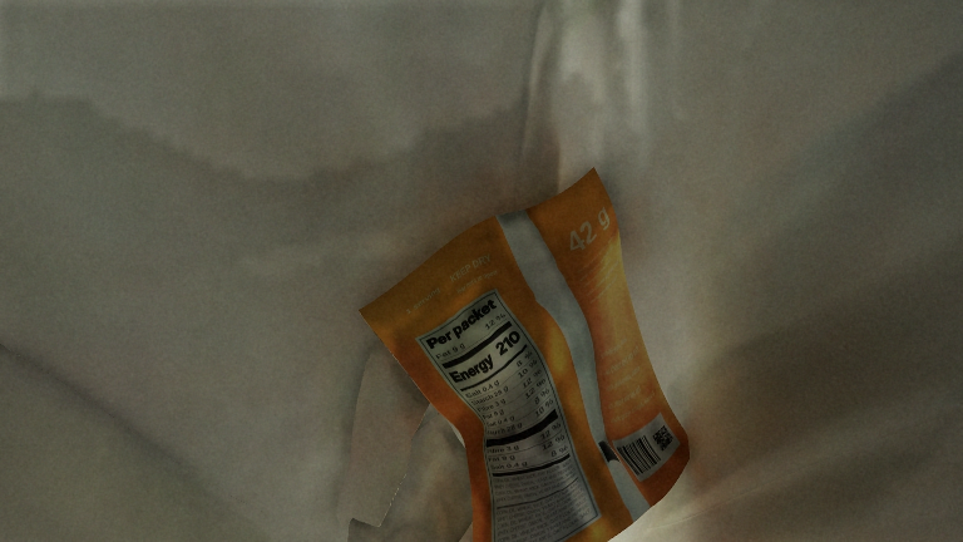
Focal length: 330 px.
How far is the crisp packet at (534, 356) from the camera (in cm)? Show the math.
Real size ≈ 15.4 cm
Edge pixels: (470, 227), (621, 531)
Size in the image = √((621 − 470)² + (531 − 227)²) = 339 px
Distance from the camera = focal length × real size ÷ size in the image = 330 × 15.4 ÷ 339 = 15.0 cm
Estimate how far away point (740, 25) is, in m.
0.126
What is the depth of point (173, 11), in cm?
11.5
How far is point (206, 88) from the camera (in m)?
0.125
